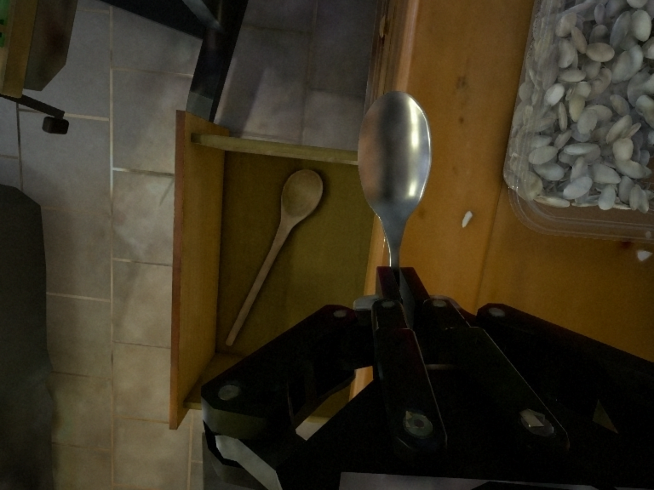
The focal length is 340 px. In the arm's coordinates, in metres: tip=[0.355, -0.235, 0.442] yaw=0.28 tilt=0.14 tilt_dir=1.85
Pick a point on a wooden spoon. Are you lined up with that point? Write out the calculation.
Wooden spoon: pixel (304, 189)
Spot straight below the gripper: (354, 213)
Gap right in the picture ≈ -0.074 m
Gap up in the picture ≈ 0.037 m
Picture right, in the arm's axes = (cos(yaw), sin(yaw)) = (cos(0.28), sin(0.28)) = (0.961, 0.276)
Picture up, in the arm's axes = (-sin(yaw), cos(yaw)) = (-0.276, 0.961)
Move = gap right · picture right + gap up · picture up = -0.074 · (0.961, 0.276) + 0.037 · (-0.276, 0.961) = (-0.081, 0.015) m
New position = tip + move = (0.355, -0.235) + (-0.081, 0.015) = (0.274, -0.220) m
Length of the move = √((-0.081)² + 0.015²) = 0.082 m
Lined up (within 0.02 m)? 0.082 ≥ 0.02, so no
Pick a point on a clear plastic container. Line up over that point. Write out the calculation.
Clear plastic container: pixel (546, 41)
Spot straight below the gripper: (354, 213)
Gap right in the picture ≈ 0.080 m
Gap up in the picture ≈ 0.120 m
Picture right, in the arm's axes = (cos(yaw), sin(yaw)) = (cos(0.28), sin(0.28)) = (0.961, 0.276)
Picture up, in the arm's axes = (-sin(yaw), cos(yaw)) = (-0.276, 0.961)
Move = gap right · picture right + gap up · picture up = 0.080 · (0.961, 0.276) + 0.120 · (-0.276, 0.961) = (0.044, 0.137) m
New position = tip + move = (0.355, -0.235) + (0.044, 0.137) = (0.399, -0.098) m
Length of the move = √(0.044² + 0.137²) = 0.144 m
Lined up before the move (within 0.02 m)? 0.144 ≥ 0.02, so no
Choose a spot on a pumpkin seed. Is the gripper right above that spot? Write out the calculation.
Pumpkin seed: pixel (574, 109)
Spot straight below the gripper: (354, 213)
Gap right in the picture ≈ 0.122 m
Gap up in the picture ≈ 0.093 m
Picture right, in the arm's axes = (cos(yaw), sin(yaw)) = (cos(0.28), sin(0.28)) = (0.961, 0.276)
Picture up, in the arm's axes = (-sin(yaw), cos(yaw)) = (-0.276, 0.961)
Move = gap right · picture right + gap up · picture up = 0.122 · (0.961, 0.276) + 0.093 · (-0.276, 0.961) = (0.092, 0.123) m
New position = tip + move = (0.355, -0.235) + (0.092, 0.123) = (0.447, -0.112) m
Length of the move = √(0.092² + 0.123²) = 0.154 m
Lined up (within 0.02 m)? 0.154 ≥ 0.02, so no
